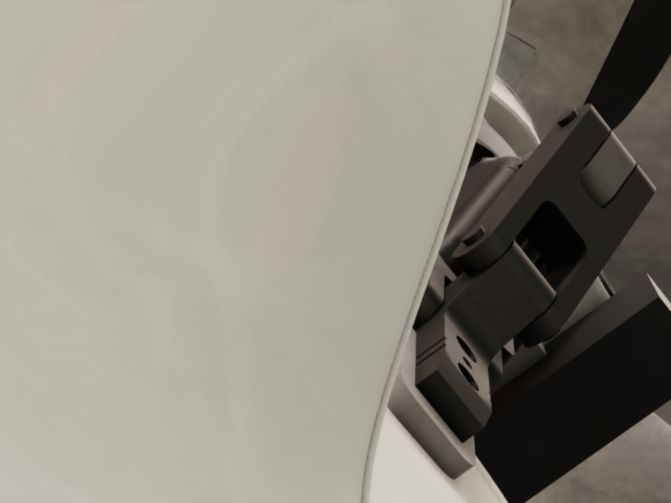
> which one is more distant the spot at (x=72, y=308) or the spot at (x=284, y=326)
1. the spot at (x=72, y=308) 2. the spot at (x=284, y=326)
2. the spot at (x=284, y=326)
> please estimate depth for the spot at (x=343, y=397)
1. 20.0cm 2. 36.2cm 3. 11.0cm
1. 20.0cm
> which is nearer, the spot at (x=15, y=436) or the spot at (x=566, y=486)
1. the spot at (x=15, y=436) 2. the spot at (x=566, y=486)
1. the spot at (x=15, y=436)
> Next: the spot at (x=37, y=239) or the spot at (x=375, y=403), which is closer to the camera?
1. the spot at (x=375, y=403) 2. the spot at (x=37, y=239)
2. the spot at (x=37, y=239)
